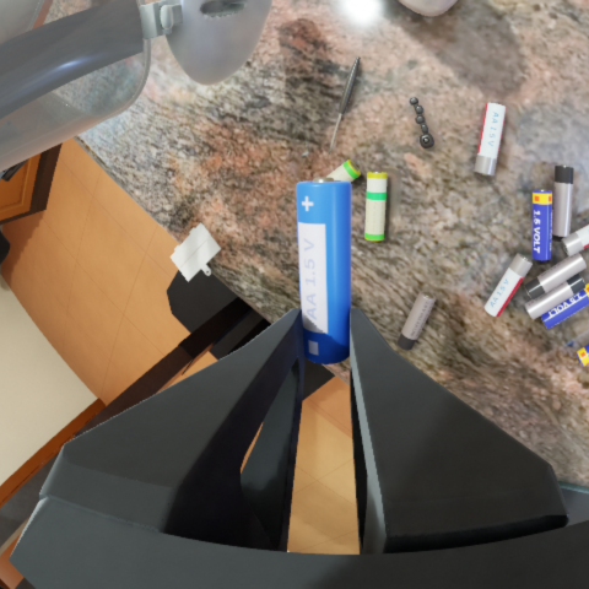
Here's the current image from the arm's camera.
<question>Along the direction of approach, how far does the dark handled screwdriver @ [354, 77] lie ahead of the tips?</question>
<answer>about 0.189 metres</answer>
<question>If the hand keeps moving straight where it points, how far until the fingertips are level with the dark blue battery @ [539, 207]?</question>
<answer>about 0.135 metres</answer>
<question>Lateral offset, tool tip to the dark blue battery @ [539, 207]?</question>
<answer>right by 0.135 metres</answer>
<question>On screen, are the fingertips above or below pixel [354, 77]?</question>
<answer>below</answer>
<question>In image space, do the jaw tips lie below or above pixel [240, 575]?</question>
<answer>above</answer>
